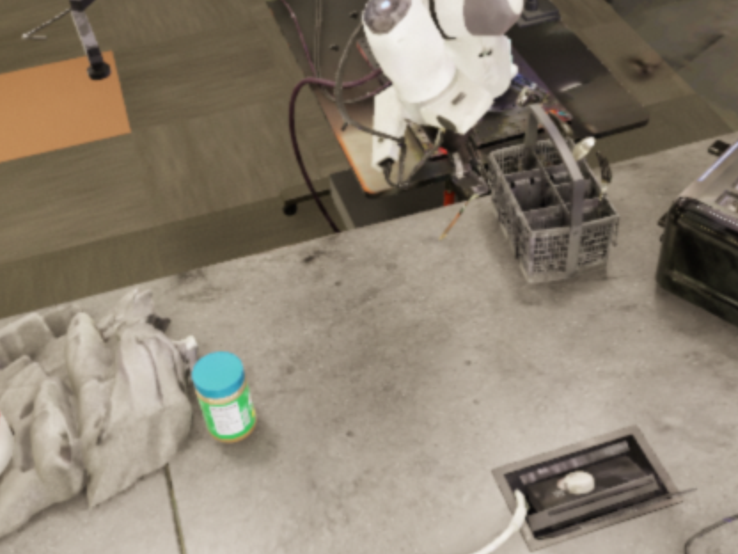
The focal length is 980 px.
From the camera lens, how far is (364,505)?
1354 mm

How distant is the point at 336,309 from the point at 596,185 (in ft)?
1.577

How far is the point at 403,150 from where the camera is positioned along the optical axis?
1291 millimetres

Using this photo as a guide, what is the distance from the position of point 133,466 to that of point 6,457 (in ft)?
0.622

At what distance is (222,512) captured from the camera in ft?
4.466

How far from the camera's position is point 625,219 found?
173.5 cm

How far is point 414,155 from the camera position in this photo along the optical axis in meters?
1.897

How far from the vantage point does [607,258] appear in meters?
1.636

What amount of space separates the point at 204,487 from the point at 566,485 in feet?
1.679

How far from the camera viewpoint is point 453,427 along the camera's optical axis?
1.439m

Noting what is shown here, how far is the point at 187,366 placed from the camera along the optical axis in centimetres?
148.5

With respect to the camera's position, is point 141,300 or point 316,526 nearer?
point 316,526

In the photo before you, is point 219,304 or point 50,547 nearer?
point 50,547

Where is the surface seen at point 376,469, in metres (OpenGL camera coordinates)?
(0.011, -0.275, -1.394)

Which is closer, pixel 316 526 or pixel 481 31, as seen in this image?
pixel 481 31

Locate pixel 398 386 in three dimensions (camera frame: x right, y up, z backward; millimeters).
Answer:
(45, -167, -1499)

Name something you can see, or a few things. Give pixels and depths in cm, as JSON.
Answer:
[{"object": "white cable", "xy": [518, 522], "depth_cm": 128.2}, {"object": "peanut butter jar", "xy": [226, 418], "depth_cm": 139.6}, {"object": "grey rack", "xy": [566, 203], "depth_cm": 167.2}, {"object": "grey cloth", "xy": [105, 403], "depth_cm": 140.5}]

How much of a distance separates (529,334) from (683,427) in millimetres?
276
